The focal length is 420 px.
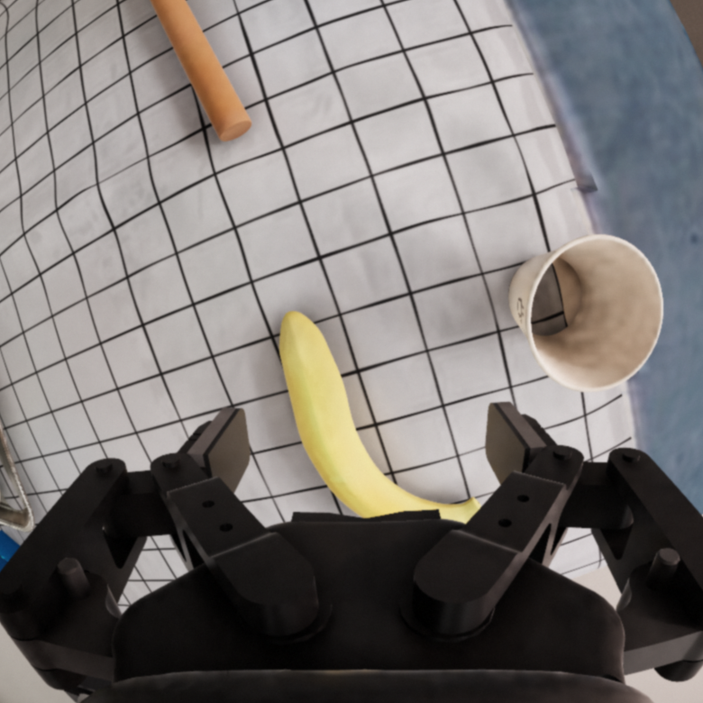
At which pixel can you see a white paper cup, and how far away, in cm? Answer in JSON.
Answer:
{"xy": [622, 324], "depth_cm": 19.9}

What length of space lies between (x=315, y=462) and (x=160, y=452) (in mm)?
139

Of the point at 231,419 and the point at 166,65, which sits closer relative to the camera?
the point at 231,419

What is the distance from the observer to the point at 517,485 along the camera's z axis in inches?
3.13

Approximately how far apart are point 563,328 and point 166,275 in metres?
0.273

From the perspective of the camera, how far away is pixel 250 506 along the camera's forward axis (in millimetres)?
317

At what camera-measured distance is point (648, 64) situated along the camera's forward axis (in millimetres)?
199

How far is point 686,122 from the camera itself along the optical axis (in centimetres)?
20.5

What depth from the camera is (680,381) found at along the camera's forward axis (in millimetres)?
251

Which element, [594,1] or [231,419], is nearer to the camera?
[231,419]

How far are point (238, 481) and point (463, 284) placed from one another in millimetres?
181

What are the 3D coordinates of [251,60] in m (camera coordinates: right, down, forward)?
(-0.071, -0.195, 0.235)

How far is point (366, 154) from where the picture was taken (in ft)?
0.794

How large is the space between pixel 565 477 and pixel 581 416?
20.9cm

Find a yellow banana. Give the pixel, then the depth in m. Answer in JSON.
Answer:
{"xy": [340, 460], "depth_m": 0.260}

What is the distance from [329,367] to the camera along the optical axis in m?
0.254

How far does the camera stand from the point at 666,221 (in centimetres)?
22.6

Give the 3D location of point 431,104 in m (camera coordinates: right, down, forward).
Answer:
(0.049, -0.152, 0.228)
